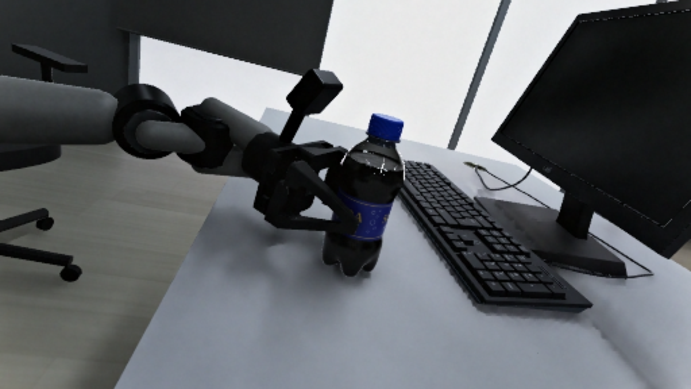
### Given the black keyboard at (501,276) and the surface at (419,239), return the one farther from the camera.
surface at (419,239)

### What distance is the dark soda bottle at (363,166) from the camera at? [m] Leave out the unit.
0.313

### Checking: how far is the dark soda bottle at (363,166) from the black keyboard at (501,276)? [m] Leave out the unit.
0.208

### Please compute the straight-line distance between the surface at (390,326) and the surface at (639,64). [m] Leave out the unit.
0.501

### How far apart are the surface at (35,108) and the surface at (495,341) in real space, point to point? [m] Leave out the unit.
0.446

### camera to the surface at (284,219) longer than camera to the surface at (639,64)? True or false?
false

